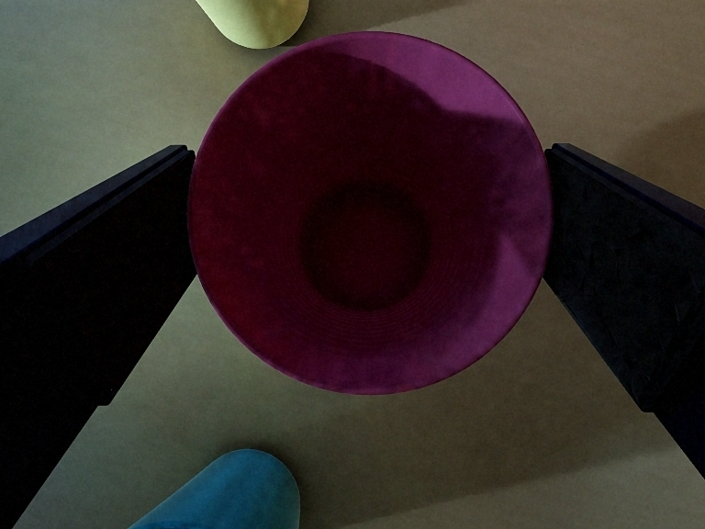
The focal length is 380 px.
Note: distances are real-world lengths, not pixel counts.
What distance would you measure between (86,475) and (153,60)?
0.239 metres

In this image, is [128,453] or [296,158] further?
[128,453]

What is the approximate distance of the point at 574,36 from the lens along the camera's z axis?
0.705 ft

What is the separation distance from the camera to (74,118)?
22.0 cm

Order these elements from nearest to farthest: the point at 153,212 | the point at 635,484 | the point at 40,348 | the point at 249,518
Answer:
the point at 40,348 → the point at 153,212 → the point at 249,518 → the point at 635,484

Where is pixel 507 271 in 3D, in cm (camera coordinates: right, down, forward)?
(3.6, 0.2, 8.9)

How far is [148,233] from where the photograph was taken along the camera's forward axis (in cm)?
6.6

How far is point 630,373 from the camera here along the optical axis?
2.25 inches

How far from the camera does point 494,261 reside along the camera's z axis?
9.7 centimetres

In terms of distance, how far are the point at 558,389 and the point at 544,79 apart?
0.173 metres

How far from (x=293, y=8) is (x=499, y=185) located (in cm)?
16.2

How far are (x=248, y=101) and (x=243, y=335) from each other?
0.051m

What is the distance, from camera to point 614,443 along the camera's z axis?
0.668 feet

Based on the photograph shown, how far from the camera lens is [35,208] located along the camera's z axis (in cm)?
21.8

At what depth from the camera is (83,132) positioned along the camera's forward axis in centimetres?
22.0

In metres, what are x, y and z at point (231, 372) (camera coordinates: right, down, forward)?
(-0.067, 0.060, 0.211)

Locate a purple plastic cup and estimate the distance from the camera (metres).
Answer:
(389,230), 0.162 metres

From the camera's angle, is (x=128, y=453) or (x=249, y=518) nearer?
(x=249, y=518)
